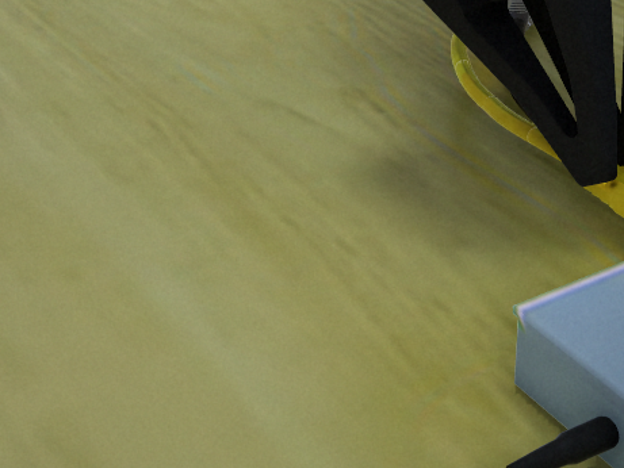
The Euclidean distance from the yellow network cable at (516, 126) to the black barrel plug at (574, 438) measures 14.4 centimeters.
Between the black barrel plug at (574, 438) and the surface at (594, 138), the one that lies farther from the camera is the surface at (594, 138).
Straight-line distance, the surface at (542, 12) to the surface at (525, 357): 12.7 centimeters.
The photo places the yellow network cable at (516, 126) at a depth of 43.7 centimeters.
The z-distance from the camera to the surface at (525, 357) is 34.7 centimeters.
